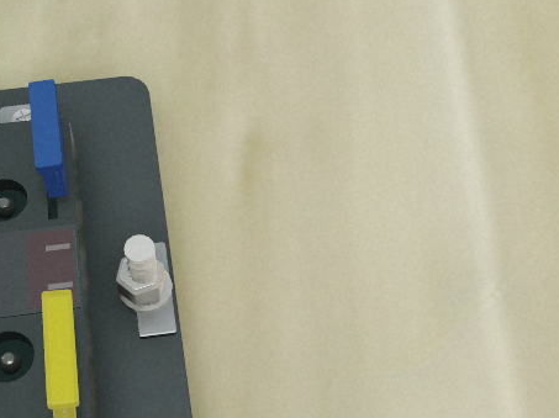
I'd like to know the distance between the blue fuse at pixel <46, 130> and the yellow fuse at pixel <59, 319>.
Roughly 3.4 cm in a straight line.
I'd like to know the distance between pixel <405, 144> and pixel <156, 264>.
Roughly 6.3 cm in a straight line.
I'd like to know the distance between pixel <210, 104> and pixel <53, 65>.
Roughly 3.5 cm in a straight line.
I'd like to know the distance between pixel <153, 301> and pixel <82, 225>.
Roughly 2.0 cm in a straight line.
Seen from the camera, which is farther off, pixel <156, 264> or pixel <53, 65>?
Pixel <53, 65>, by depth.
Is the yellow fuse at pixel <59, 319> nearer the camera than pixel <405, 144>, or is it the reverse?
The yellow fuse at pixel <59, 319> sits closer.
Which one's nearer, the blue fuse at pixel <46, 130> or pixel <210, 104>?
The blue fuse at pixel <46, 130> is in front.
Find the distance between pixel <153, 301> and the camera.
It's about 16.2 cm away.
